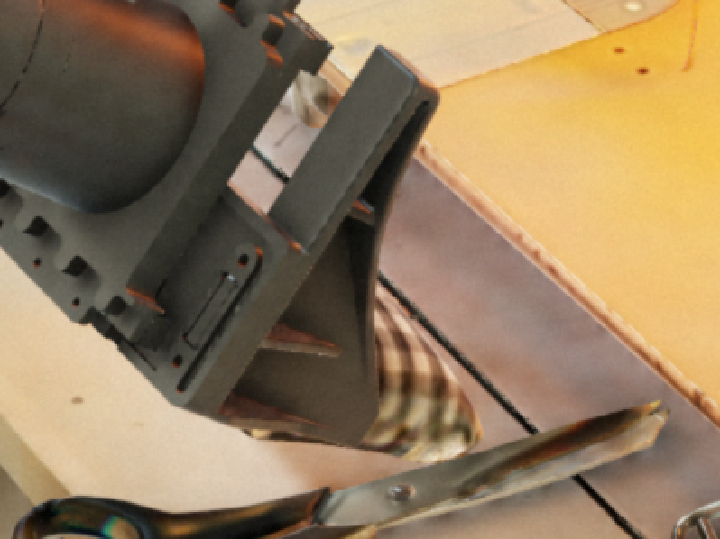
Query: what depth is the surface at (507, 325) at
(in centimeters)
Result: 123.1 cm or so.
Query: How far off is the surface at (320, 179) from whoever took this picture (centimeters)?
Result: That's 101.2 cm.
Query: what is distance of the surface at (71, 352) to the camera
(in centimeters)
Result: Around 122.0 cm.
